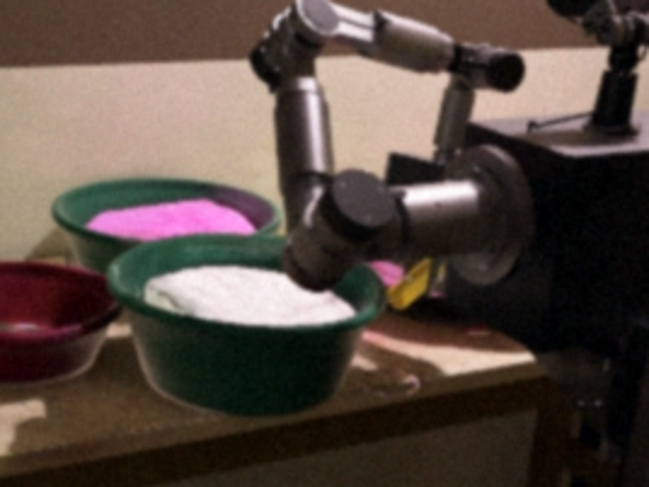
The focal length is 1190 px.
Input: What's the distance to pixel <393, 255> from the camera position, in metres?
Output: It's 1.30m away.
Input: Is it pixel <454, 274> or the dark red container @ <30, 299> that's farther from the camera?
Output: The dark red container @ <30, 299> is more distant.
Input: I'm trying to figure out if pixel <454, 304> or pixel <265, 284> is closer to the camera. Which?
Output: It's pixel <454, 304>.
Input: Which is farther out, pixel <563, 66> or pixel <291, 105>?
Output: Pixel <563, 66> is deeper.
